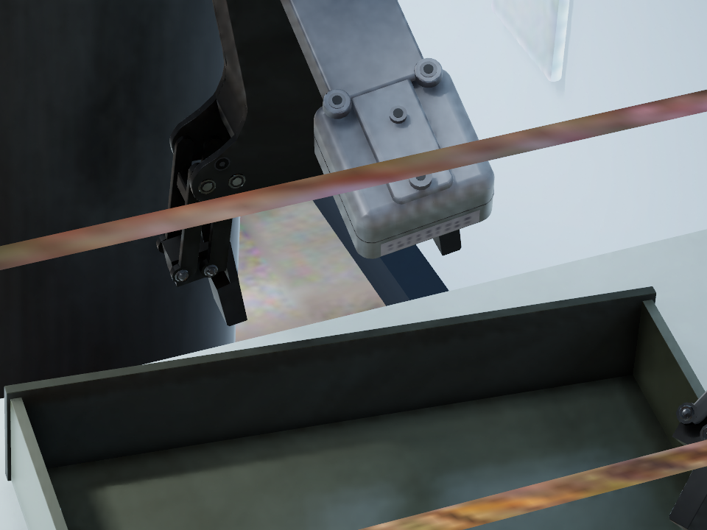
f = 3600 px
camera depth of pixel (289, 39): 3.8 feet.
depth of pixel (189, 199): 3.9 feet.
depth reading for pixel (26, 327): 4.4 feet.
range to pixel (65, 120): 4.2 feet.
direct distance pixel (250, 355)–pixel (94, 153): 0.4 feet.
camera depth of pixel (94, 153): 4.2 feet.
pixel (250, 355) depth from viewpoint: 4.0 feet.
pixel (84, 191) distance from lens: 4.3 feet.
